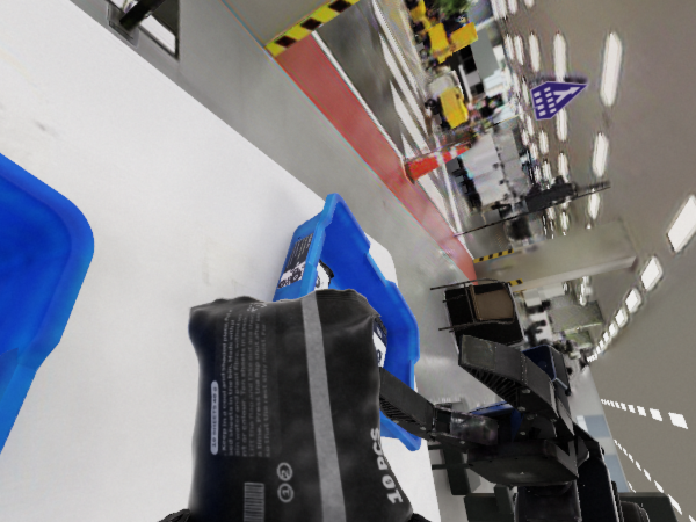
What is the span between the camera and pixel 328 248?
596 mm

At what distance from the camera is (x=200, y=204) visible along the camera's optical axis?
0.406m

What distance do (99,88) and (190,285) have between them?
189 mm

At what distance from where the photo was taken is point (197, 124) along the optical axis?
441mm

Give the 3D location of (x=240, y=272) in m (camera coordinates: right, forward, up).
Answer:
(-0.125, 0.434, -0.014)

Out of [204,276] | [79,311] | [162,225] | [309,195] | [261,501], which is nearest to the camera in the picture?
[261,501]

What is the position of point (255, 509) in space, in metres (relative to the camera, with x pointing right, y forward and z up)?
(-0.029, 0.114, -0.076)

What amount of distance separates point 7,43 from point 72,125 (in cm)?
6.4

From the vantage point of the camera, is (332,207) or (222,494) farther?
(332,207)

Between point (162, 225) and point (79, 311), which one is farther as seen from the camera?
point (162, 225)

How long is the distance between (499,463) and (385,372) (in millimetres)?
119

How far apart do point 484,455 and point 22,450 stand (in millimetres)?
340

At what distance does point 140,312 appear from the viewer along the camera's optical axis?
0.303 metres

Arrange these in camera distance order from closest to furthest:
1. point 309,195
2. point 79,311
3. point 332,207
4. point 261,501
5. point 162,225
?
point 261,501
point 79,311
point 162,225
point 332,207
point 309,195

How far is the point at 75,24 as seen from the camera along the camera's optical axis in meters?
0.329

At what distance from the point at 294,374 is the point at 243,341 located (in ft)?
0.071

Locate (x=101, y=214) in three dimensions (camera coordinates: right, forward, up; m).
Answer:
(-0.198, 0.297, 0.037)

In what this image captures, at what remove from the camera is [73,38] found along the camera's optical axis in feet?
1.058

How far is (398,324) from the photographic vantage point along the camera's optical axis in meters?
0.708

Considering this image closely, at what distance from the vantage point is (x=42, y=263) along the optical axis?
0.193 meters

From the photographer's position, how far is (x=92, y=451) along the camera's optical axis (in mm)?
239

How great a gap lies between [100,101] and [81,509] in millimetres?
315

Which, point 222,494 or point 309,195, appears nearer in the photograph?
point 222,494
